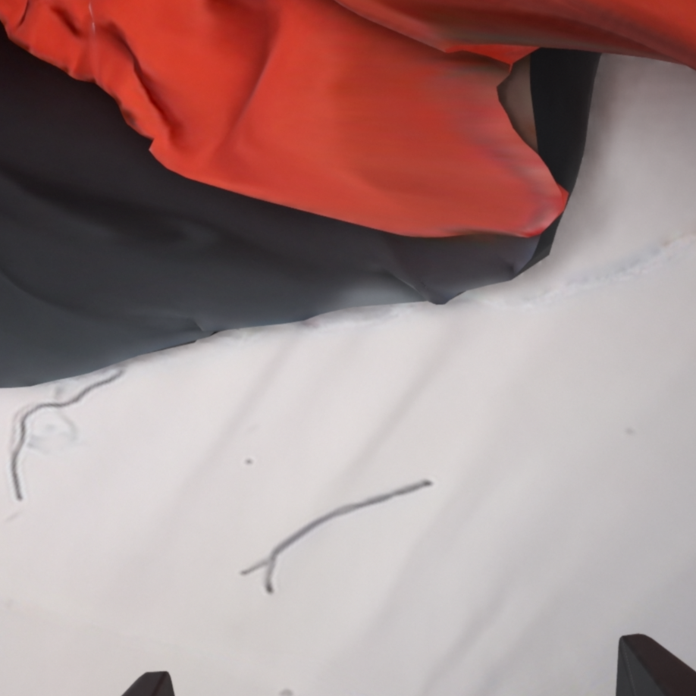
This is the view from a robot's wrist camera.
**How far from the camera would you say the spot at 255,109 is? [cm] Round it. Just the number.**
14

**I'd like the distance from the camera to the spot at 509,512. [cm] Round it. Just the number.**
22

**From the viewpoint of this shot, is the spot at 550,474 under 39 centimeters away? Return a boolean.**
True

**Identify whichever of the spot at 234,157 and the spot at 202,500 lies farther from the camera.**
spot at 202,500

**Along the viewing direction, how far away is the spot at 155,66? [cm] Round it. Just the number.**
14

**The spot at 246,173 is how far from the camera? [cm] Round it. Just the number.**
15

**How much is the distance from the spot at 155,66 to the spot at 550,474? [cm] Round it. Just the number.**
13

